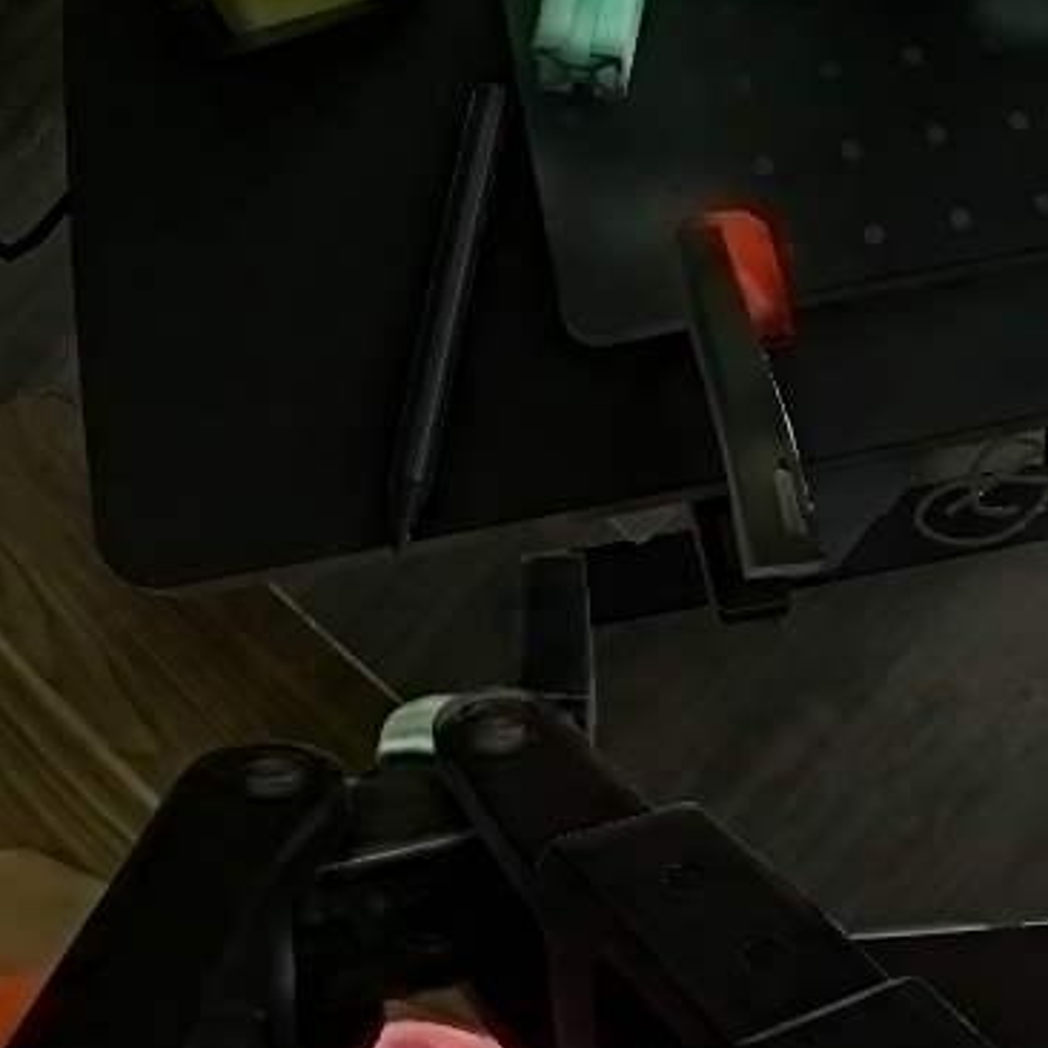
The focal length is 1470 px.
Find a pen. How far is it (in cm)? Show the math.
Position in the image: (485, 156)
Opposite edges: (395, 555), (492, 83)
Size in pixels = √((492 − 395)² + (555 − 83)²) = 482 px
True size ≈ 13.8 cm
Depth = focal length × true size / size in pixels = 1470 × 13.8 / 482 = 42.1 cm
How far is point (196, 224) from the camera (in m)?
0.42
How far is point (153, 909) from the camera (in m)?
0.10
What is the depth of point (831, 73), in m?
0.41
